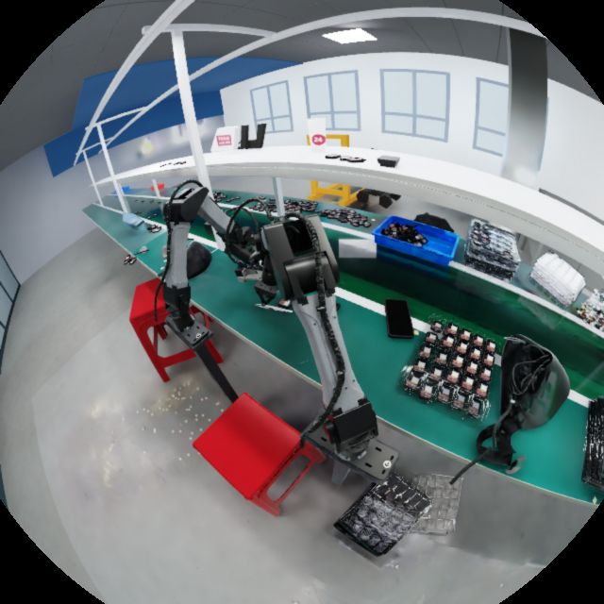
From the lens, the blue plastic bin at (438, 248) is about 100 centimetres away.
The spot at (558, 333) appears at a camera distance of 57 centimetres.
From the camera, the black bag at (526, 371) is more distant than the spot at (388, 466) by 6 centimetres.
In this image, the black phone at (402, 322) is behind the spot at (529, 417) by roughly 33 centimetres.
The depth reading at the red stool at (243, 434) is 75 centimetres.
